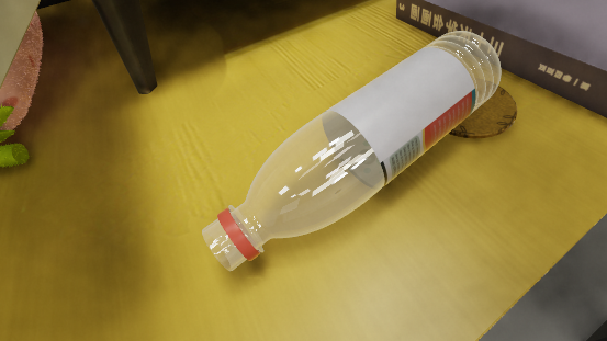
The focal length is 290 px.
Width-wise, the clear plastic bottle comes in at 5.7 cm.
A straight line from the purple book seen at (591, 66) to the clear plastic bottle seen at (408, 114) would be 16.3 cm long.
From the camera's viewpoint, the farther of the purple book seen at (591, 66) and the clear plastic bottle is the purple book.
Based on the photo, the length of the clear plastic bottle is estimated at 21.5 cm.
